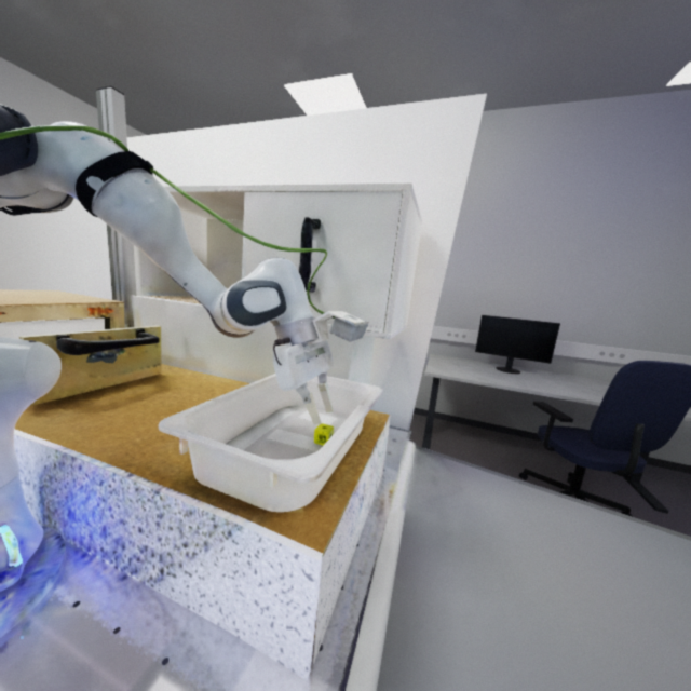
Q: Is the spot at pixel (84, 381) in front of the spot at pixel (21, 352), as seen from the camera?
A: No.
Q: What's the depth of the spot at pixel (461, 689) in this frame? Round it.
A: 40cm.
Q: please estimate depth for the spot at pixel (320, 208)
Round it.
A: 80cm.
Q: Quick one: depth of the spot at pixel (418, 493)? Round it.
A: 78cm.
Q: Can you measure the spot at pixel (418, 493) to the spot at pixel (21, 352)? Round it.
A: 87cm.
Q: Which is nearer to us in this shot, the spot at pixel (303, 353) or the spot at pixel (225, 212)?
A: The spot at pixel (303, 353).
